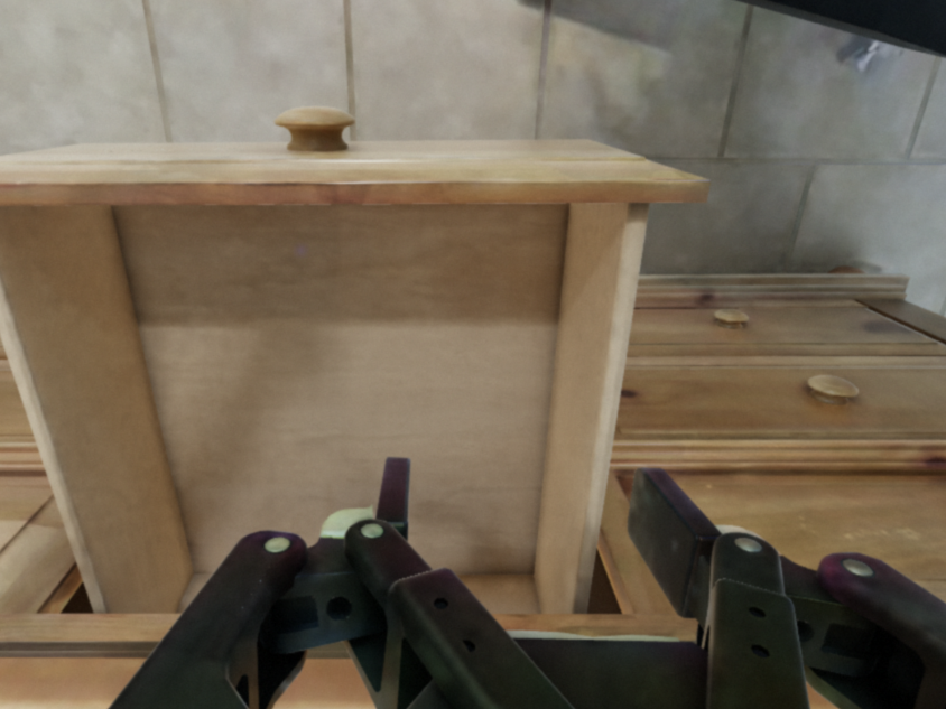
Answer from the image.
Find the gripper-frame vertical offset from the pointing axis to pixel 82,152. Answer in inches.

4.2 in up

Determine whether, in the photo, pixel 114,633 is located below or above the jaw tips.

below

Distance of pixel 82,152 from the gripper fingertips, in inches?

12.1 in

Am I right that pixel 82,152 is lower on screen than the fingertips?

no

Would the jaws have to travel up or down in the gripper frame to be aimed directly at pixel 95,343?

down

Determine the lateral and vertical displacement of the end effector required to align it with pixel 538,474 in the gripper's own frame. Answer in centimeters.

7.4 cm right; 14.9 cm down

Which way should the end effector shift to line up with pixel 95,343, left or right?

left

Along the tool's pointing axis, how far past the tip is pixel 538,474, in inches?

12.0 in

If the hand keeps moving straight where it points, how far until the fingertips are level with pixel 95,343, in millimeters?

227 mm

